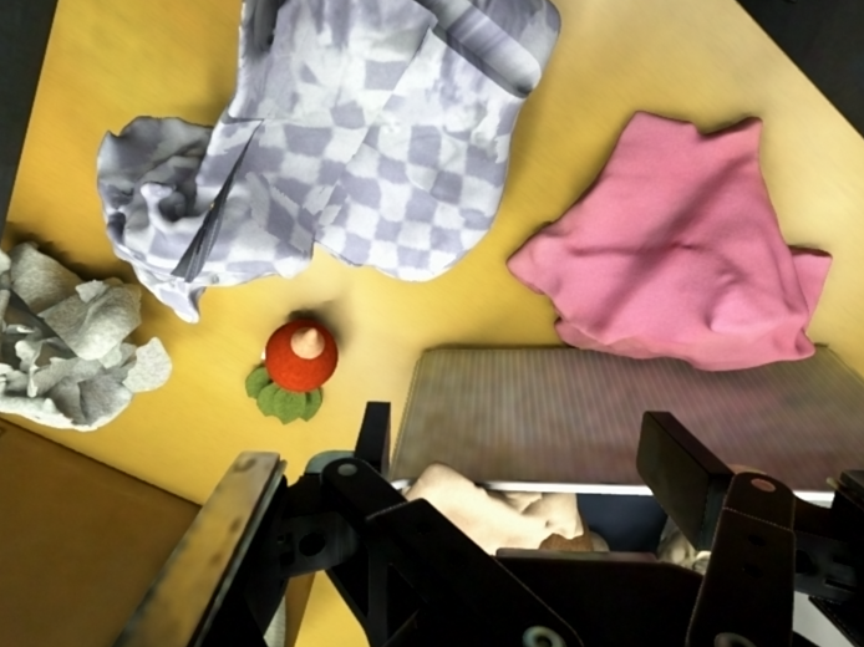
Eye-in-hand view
Looking down the gripper's axis, the fingertips are behind the turnip plushie at pixel (301, 347) by 23.7 centimetres.
Looking down the gripper's axis, the fingertips are behind the pink shirt at pixel (690, 250) by 18.4 centimetres.
The lateral offset of the white towel at pixel (15, 327) from the gripper fingertips is 36.0 centimetres to the left.
The gripper's remaining advance to be level with the white towel at pixel (15, 327) is 22.5 centimetres.
Measured along the approach axis, the fingertips are short of the checkered shirt at pixel (381, 91) by 14.3 centimetres.
Getting the TCP in line with the checkered shirt at pixel (381, 91) takes 5.4 centimetres to the left and 11.7 centimetres up.
Judging by the wrist camera, the tool tip reaches alignment with the pink shirt at pixel (690, 250) by moving up.
